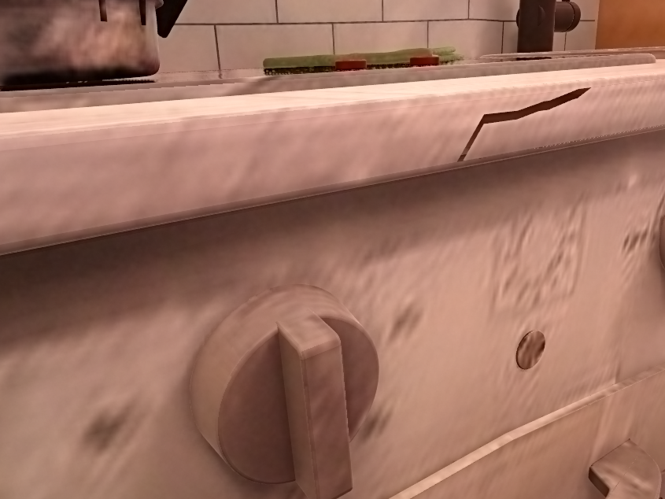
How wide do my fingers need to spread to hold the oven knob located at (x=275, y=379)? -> 4.2 centimetres.
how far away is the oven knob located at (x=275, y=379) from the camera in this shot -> 10.2 centimetres.
